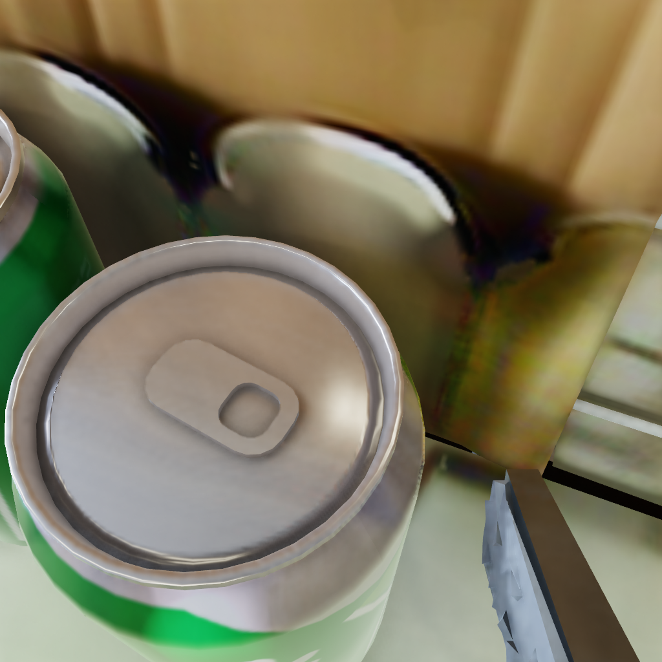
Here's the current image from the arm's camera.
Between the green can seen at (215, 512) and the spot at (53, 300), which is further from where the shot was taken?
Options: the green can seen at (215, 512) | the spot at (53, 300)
the spot at (53, 300)
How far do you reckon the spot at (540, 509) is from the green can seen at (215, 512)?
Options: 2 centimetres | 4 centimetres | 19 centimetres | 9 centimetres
4 centimetres
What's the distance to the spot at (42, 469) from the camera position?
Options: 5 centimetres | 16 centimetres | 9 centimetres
9 centimetres
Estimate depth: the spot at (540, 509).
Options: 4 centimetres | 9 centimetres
9 centimetres
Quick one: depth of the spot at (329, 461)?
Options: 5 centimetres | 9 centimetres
9 centimetres
